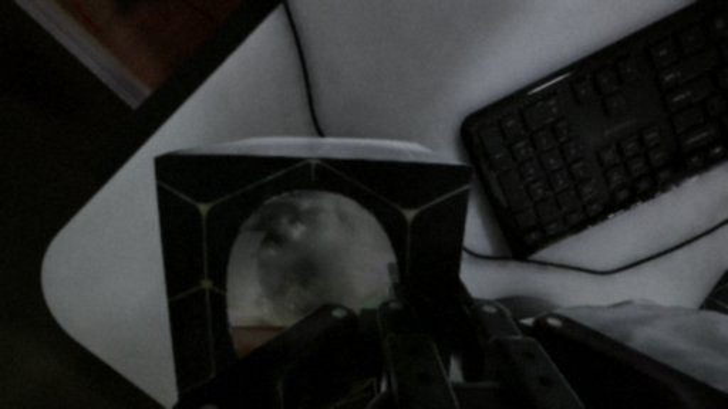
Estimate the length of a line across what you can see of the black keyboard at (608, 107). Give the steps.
Real size: about 13.6 cm
Edges: (585, 57), (651, 198)
Size in the image = sqrt((651 - 585)^2 + (198 - 57)^2) = 156 px
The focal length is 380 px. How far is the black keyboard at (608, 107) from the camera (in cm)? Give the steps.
Distance from the camera = focal length * real size / size in the image = 380 * 13.6 / 156 = 33.1 cm
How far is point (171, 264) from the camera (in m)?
0.140
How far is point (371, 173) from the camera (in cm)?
13.3
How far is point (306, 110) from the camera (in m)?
0.313
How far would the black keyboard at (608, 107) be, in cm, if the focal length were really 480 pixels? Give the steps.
Distance from the camera = focal length * real size / size in the image = 480 * 13.6 / 156 = 41.8 cm
